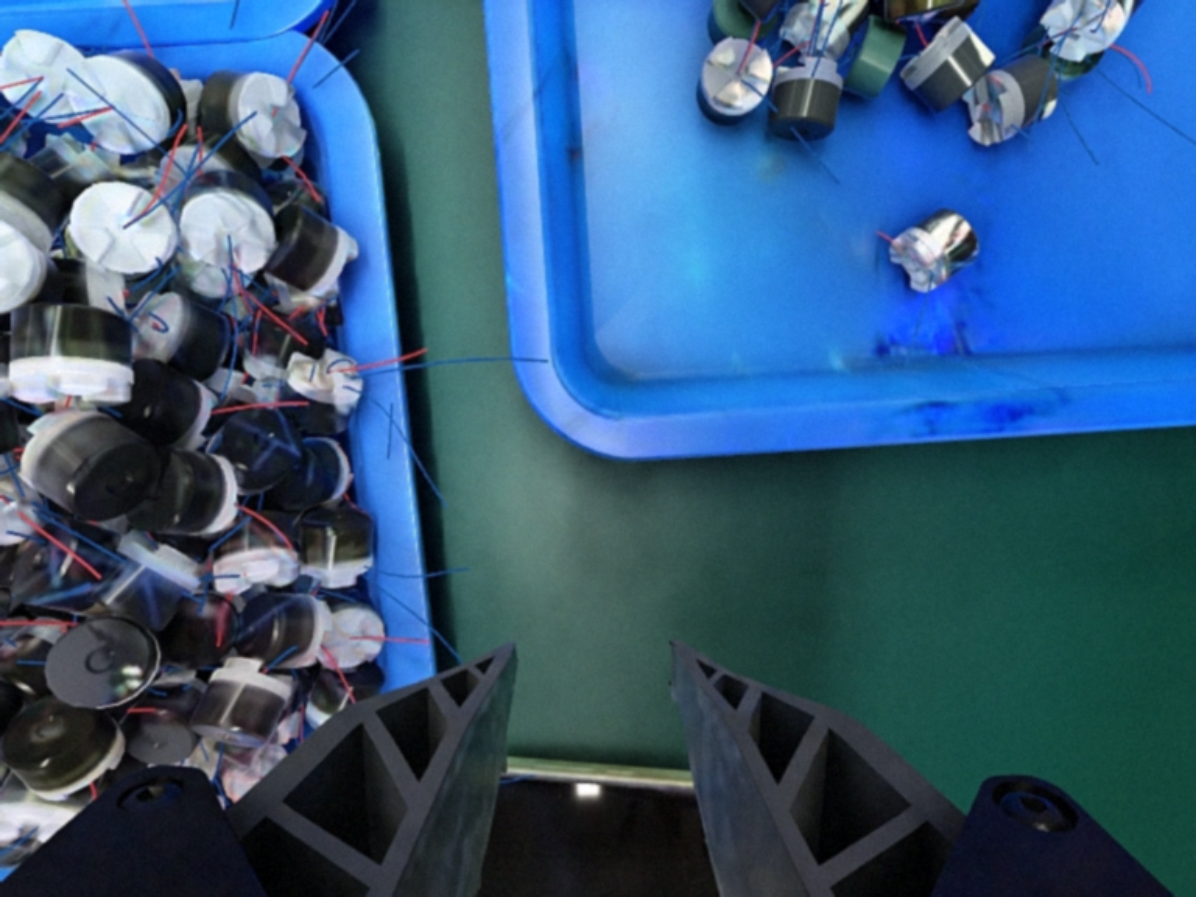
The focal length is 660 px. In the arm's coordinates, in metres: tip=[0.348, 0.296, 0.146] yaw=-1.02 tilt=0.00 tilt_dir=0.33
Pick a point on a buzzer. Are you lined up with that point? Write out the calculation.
Buzzer: at (87, 466)
Going straight down, the gripper lands at: (591, 522)
Gap right in the image ≈ -0.100 m
Gap up in the image ≈ 0.036 m
Image right, in the arm's axes = (cos(yaw), sin(yaw)) = (cos(-1.02), sin(-1.02)) = (0.523, -0.852)
Image up, in the arm's axes = (-sin(yaw), cos(yaw)) = (0.852, 0.523)
Move = gap right · image right + gap up · image up = -0.100 · (0.523, -0.852) + 0.036 · (0.852, 0.523) = (-0.022, 0.104) m
New position = tip + move = (0.348, 0.296) + (-0.022, 0.104) = (0.326, 0.400) m
Distance to move = √((-0.022)² + 0.104²) = 0.106 m
Lined up (within 0.02 m)? 0.106 ≥ 0.02, so no
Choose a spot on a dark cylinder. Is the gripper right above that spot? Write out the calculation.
Dark cylinder: at (1065, 69)
Going straight down, the gripper lands at: (591, 522)
Gap right in the image ≈ 0.141 m
Gap up in the image ≈ 0.146 m
Image right, in the arm's axes = (cos(yaw), sin(yaw)) = (cos(-1.02), sin(-1.02)) = (0.523, -0.852)
Image up, in the arm's axes = (-sin(yaw), cos(yaw)) = (0.852, 0.523)
Move = gap right · image right + gap up · image up = 0.141 · (0.523, -0.852) + 0.146 · (0.852, 0.523) = (0.198, -0.044) m
New position = tip + move = (0.348, 0.296) + (0.198, -0.044) = (0.546, 0.252) m
Distance to move = √(0.198² + (-0.044)²) = 0.203 m
Lined up (within 0.02 m)? 0.203 ≥ 0.02, so no
